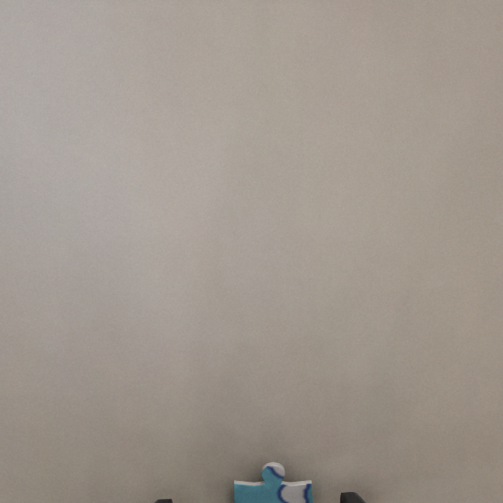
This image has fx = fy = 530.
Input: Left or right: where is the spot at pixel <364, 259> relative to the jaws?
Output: right
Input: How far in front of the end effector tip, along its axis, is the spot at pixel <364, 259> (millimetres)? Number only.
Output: 7
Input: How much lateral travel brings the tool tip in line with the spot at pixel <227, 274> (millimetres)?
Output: left: 5
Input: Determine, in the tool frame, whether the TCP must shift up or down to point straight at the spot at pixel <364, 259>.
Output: up
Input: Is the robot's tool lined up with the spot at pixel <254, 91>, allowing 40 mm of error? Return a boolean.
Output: false
